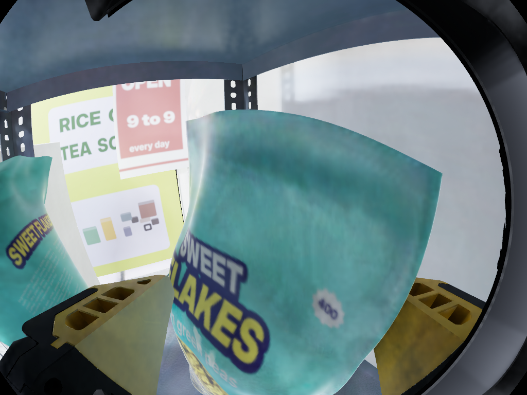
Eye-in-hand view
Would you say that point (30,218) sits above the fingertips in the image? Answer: yes
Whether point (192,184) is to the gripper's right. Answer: no
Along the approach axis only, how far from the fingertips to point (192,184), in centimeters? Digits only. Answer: 9.4
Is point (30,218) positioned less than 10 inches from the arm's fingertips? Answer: yes
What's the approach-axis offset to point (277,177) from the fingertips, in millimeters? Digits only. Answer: 6
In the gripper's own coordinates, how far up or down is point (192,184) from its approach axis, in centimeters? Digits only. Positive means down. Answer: -1.5
